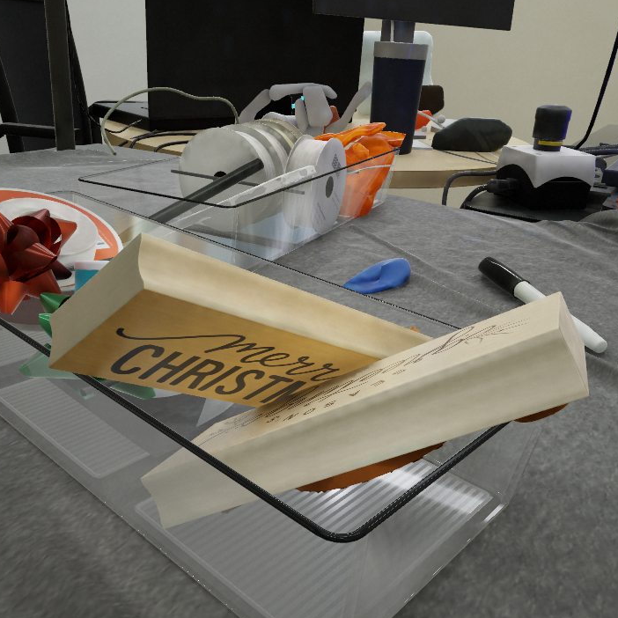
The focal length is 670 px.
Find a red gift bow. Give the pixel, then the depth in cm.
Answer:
(25,243), 26.9 cm

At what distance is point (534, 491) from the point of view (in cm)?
26.1

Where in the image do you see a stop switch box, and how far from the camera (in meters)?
(525, 173), 0.734 meters

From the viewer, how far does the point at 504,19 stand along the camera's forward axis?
1.51m

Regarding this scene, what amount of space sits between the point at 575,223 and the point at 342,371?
0.49 meters

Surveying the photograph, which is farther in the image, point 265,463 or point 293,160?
point 293,160

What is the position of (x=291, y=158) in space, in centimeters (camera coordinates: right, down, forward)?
(-1.4, -12.3, 54.7)

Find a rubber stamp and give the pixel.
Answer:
(371,406)

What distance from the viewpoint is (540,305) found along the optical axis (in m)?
0.20

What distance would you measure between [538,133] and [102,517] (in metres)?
0.66

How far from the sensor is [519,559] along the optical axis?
0.746 feet

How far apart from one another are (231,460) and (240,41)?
4.054 ft

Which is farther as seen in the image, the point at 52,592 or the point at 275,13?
the point at 275,13

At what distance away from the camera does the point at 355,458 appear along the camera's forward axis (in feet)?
0.60

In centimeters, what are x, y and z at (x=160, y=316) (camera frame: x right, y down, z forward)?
(-4.0, 0.2, 18.0)

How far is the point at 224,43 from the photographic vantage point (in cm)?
127.3

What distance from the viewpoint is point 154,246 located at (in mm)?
176

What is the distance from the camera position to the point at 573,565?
22.6cm

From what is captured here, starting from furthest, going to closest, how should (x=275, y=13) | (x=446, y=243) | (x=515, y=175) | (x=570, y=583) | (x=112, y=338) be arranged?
(x=275, y=13)
(x=515, y=175)
(x=446, y=243)
(x=570, y=583)
(x=112, y=338)

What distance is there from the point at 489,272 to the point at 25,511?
1.155 feet

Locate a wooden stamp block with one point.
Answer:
(181, 299)
